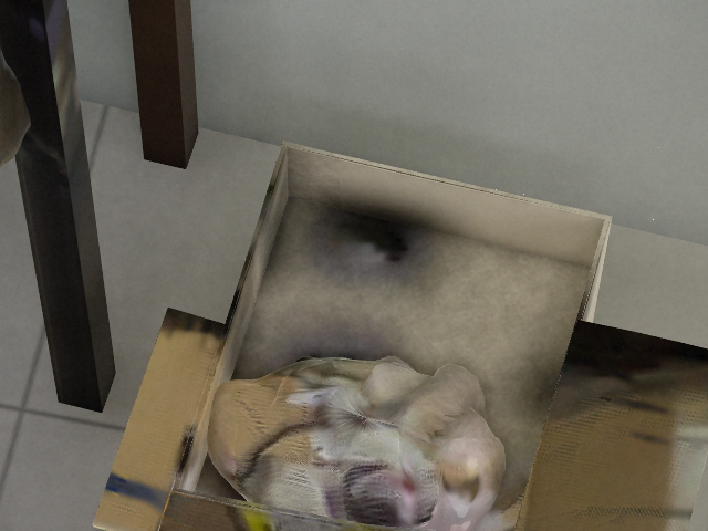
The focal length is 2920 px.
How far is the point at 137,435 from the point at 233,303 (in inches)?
5.21

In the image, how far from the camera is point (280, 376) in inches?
90.15

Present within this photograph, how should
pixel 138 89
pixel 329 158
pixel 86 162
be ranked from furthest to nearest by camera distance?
pixel 138 89
pixel 329 158
pixel 86 162

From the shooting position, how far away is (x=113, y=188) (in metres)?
2.603

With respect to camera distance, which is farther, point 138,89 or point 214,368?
point 138,89

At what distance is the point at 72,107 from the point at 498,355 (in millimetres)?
449

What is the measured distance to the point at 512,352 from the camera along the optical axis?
2.345 m

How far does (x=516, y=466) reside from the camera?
229.8 cm

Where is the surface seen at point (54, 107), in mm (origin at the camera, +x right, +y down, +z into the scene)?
(-209, -110, 2040)

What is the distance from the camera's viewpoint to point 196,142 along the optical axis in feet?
8.609

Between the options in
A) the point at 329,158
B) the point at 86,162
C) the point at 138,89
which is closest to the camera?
the point at 86,162

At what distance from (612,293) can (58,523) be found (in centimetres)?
52.1

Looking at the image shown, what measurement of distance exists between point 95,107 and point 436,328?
45.8cm

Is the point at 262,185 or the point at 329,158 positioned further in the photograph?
the point at 262,185

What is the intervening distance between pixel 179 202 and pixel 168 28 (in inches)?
9.43

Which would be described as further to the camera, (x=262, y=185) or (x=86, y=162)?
(x=262, y=185)

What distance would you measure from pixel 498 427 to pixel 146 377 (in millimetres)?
285

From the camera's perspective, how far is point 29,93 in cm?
203.1

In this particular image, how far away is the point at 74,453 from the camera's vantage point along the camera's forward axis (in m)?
2.484

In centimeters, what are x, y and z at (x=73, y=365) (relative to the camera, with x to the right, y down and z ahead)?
(-23.3, 8.3, 242.8)

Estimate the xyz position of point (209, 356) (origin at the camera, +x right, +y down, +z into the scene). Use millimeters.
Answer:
(-112, 71, 2260)

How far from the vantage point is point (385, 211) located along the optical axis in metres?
2.390

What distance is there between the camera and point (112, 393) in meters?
2.510
